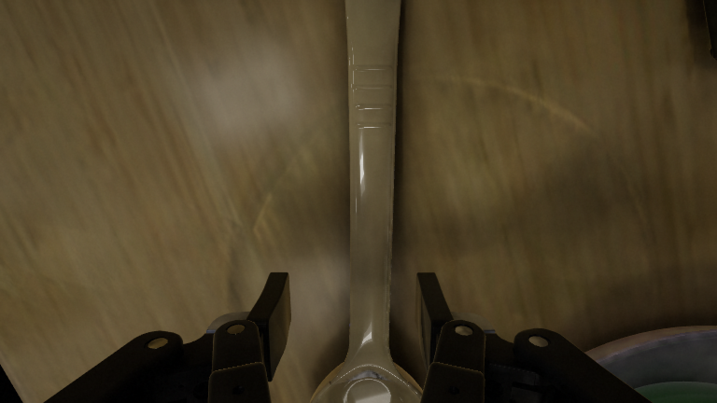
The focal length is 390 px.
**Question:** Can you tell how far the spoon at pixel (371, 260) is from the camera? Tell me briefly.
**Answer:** The range from the camera to the spoon at pixel (371, 260) is 17.2 centimetres.

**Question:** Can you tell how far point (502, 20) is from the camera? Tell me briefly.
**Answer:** The range from the camera to point (502, 20) is 17.0 centimetres.

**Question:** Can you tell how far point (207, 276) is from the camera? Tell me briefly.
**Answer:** The range from the camera to point (207, 276) is 19.7 centimetres.

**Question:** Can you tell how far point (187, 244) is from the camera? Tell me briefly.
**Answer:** The range from the camera to point (187, 244) is 19.3 centimetres.

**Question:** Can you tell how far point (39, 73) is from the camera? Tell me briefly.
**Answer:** The range from the camera to point (39, 73) is 17.5 centimetres.

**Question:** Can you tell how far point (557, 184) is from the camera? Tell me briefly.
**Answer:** The range from the camera to point (557, 184) is 18.6 centimetres.

